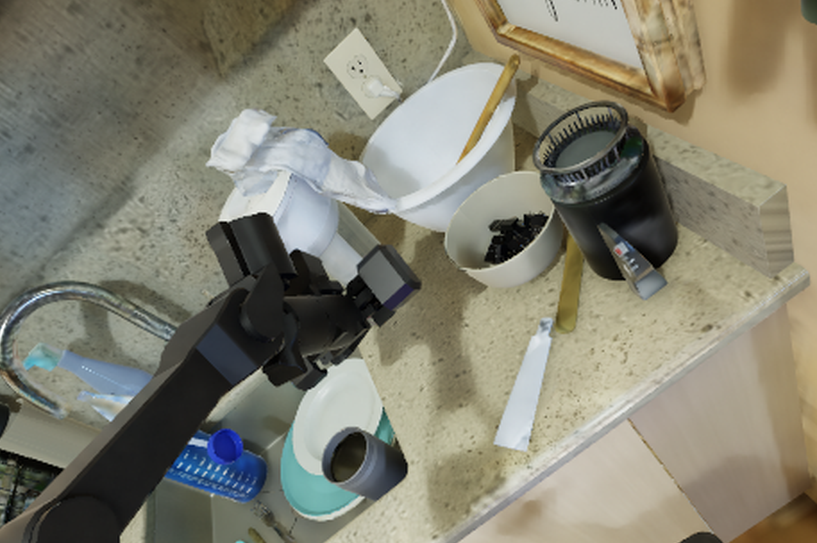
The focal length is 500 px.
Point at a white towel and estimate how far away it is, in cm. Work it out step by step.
Position in the image: (260, 154)
Endpoints: (218, 139), (395, 208)
Size in the image = √((395 − 218)² + (208 − 139)²) = 190 px
Actual size ≈ 24.2 cm
Depth = focal length × actual size / size in the image = 500 × 24.2 / 190 = 63.7 cm
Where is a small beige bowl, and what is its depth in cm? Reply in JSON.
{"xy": [513, 202], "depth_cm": 70.7}
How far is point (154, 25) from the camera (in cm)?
69.4
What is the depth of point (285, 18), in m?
0.742
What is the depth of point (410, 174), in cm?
88.7
